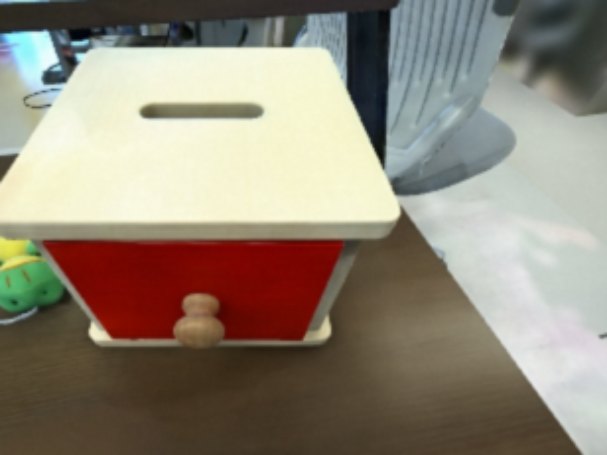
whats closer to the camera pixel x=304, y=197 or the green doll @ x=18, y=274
pixel x=304, y=197
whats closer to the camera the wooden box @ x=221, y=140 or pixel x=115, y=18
wooden box @ x=221, y=140
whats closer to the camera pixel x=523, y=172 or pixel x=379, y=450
pixel x=379, y=450
